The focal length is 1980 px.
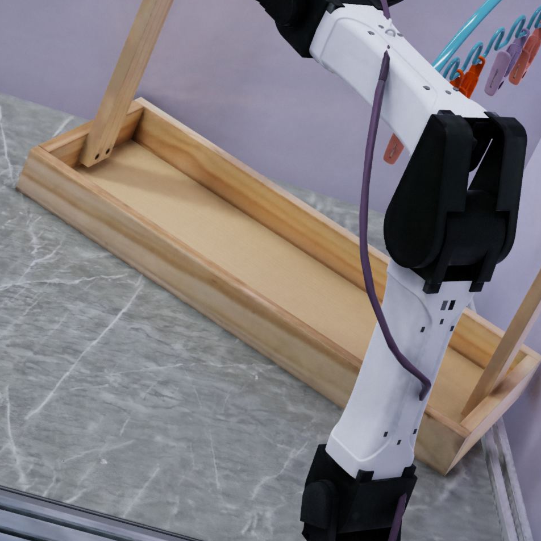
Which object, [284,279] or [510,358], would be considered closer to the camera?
[510,358]

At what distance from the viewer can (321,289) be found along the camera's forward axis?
222.7cm

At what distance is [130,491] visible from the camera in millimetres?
1813

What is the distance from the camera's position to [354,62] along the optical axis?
1.677 m

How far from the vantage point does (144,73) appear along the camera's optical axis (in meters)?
2.328

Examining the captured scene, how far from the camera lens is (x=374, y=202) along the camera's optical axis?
2.441m

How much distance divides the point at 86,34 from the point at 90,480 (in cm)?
68.0

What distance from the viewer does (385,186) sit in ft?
7.973

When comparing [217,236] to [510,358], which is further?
[217,236]

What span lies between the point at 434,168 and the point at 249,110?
2.680ft

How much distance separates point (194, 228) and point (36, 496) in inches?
21.50

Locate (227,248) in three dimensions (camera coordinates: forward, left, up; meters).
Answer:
(2.220, 0.049, 0.025)

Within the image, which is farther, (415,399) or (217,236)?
(217,236)

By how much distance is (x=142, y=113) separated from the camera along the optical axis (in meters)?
2.322

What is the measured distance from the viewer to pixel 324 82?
235.1cm

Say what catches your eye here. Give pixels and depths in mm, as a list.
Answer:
- wooden garment rack (166, 198): 2259 mm
- blue hanger (507, 62): 1992 mm

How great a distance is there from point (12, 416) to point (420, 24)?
765mm

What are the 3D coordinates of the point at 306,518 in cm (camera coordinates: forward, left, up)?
(170.5, -3.1, -21.4)
